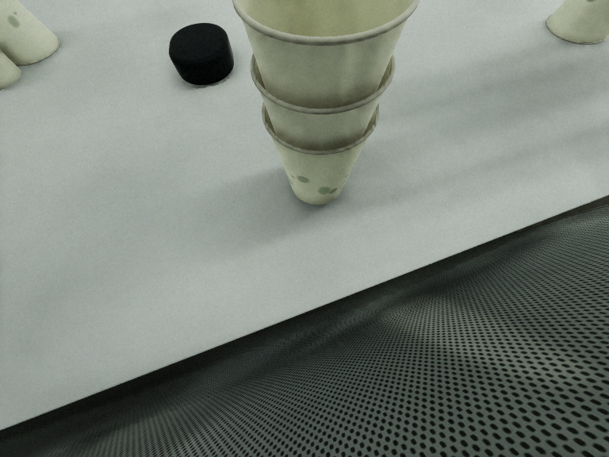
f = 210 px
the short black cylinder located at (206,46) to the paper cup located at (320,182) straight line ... 0.241 meters
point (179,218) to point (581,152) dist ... 0.403 meters
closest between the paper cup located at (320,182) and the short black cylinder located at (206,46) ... the paper cup
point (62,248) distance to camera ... 0.195 meters
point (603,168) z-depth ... 0.207 meters
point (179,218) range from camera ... 0.202 meters
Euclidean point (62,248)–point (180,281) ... 0.120 meters
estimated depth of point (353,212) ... 0.199 meters
